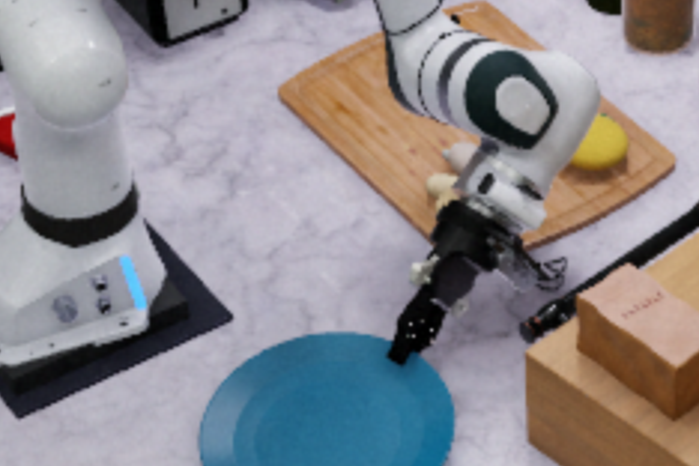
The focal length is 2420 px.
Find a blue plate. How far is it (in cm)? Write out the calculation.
Location: (359, 437)
Edges: (200, 431), (454, 431)
Size in the image = 454 - 200 = 254 px
Real size ≈ 25.6 cm
Distance from the camera = focal length * real size / size in the image = 2420 * 25.6 / 254 = 243.9 cm
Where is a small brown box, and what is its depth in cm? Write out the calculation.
Location: (643, 356)
Edges: (621, 381), (680, 299)
Size in the image = sqrt((680 - 621)^2 + (381 - 299)^2) = 101 px
Real size ≈ 9.7 cm
Distance from the camera = focal length * real size / size in the image = 2420 * 9.7 / 101 = 232.4 cm
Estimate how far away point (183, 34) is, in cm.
290.3
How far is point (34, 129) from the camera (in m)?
2.34
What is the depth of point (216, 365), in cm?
252.0
